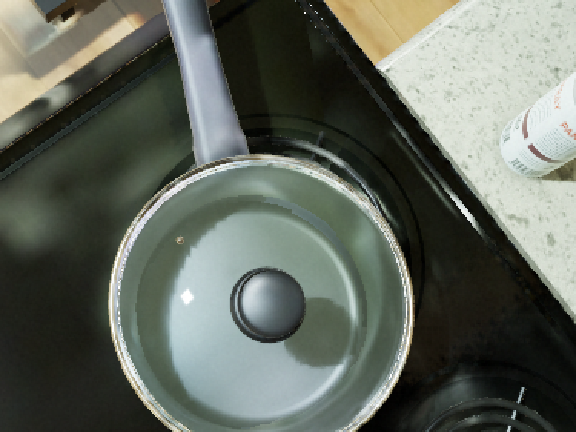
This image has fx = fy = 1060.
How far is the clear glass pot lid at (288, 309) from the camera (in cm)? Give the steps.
Real span ≈ 19.5 cm
Edge pixels: (109, 309), (414, 309)
Span in the image = 414 − 109 = 305 px
Distance = focal length × real span ÷ span in the image = 1060 × 19.5 ÷ 305 = 67.8 cm
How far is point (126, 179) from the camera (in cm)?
78.3
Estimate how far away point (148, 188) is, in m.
0.780
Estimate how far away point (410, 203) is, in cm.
81.1
